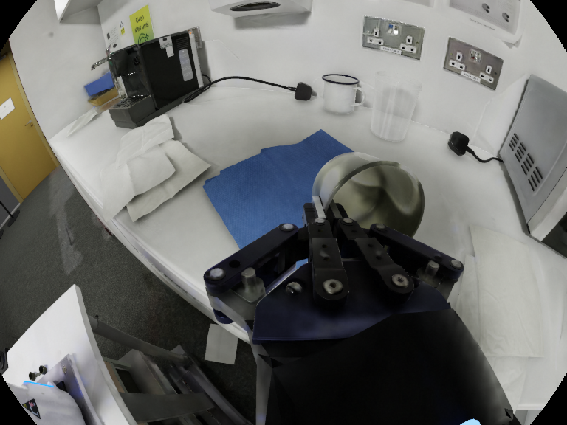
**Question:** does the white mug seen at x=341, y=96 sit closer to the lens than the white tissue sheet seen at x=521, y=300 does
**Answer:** No.

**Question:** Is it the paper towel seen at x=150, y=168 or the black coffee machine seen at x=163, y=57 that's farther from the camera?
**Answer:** black coffee machine

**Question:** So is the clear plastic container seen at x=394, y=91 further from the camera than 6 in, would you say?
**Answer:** Yes.

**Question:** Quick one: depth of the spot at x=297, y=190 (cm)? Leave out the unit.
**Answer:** 31.1

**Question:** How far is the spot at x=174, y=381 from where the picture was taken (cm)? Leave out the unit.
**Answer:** 72.4

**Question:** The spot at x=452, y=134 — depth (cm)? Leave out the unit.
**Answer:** 37.3

